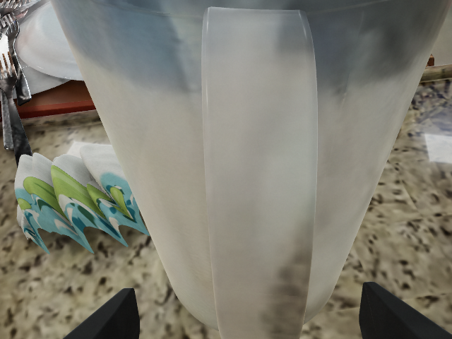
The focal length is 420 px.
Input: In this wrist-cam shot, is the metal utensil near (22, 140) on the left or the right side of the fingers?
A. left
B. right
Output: A
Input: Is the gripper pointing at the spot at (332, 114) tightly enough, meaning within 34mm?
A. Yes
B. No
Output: B
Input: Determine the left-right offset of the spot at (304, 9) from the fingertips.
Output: right 13mm
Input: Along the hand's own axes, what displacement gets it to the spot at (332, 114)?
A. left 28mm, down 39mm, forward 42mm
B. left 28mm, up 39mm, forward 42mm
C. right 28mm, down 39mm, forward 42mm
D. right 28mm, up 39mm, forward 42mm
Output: D
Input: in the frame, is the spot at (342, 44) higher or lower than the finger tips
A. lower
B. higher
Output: B
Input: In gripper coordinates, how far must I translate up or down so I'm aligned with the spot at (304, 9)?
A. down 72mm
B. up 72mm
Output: B
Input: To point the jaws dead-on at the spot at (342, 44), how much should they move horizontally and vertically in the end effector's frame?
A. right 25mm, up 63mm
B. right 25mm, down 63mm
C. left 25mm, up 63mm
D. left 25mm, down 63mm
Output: A
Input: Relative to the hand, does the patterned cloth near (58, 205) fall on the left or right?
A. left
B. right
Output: A
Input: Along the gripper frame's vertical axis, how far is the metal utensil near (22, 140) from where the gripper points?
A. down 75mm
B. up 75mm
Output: A
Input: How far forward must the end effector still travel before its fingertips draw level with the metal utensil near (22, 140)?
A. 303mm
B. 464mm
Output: A
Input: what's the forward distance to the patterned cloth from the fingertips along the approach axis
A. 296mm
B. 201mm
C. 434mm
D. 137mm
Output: B
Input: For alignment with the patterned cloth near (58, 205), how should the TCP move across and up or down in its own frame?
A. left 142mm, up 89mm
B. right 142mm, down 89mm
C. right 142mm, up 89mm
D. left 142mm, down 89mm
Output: D
